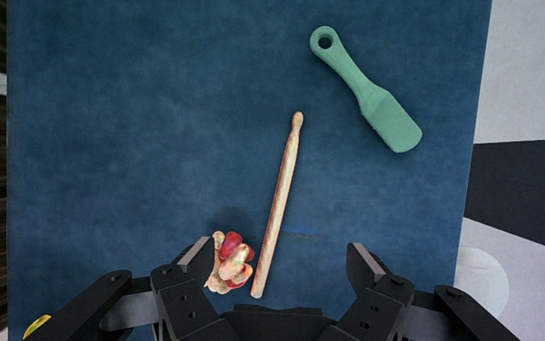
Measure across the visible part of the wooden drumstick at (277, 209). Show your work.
True size ≈ 23.7 cm
Edges: (256, 298), (300, 112)
Size in pixels = √((300 − 256)² + (298 − 112)²) = 191 px
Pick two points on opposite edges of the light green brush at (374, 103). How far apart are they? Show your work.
True size ≈ 17.0 cm
Edges: (314, 31), (412, 147)
Size in pixels = √((412 − 314)² + (147 − 31)²) = 152 px
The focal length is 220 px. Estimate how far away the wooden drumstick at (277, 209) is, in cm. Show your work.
Distance from the camera = focal length × true size ÷ size in pixels = 220 × 23.7 ÷ 191 = 27.3 cm
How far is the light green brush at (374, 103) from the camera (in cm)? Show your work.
Distance from the camera = focal length × true size ÷ size in pixels = 220 × 17.0 ÷ 152 = 24.6 cm
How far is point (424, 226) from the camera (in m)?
0.275
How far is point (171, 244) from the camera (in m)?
0.298
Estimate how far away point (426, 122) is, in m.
0.266
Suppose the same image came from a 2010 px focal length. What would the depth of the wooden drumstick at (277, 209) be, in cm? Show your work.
Distance from the camera = focal length × true size ÷ size in pixels = 2010 × 23.7 ÷ 191 = 249.4 cm
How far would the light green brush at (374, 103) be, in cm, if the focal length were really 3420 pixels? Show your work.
Distance from the camera = focal length × true size ÷ size in pixels = 3420 × 17.0 ÷ 152 = 382.5 cm
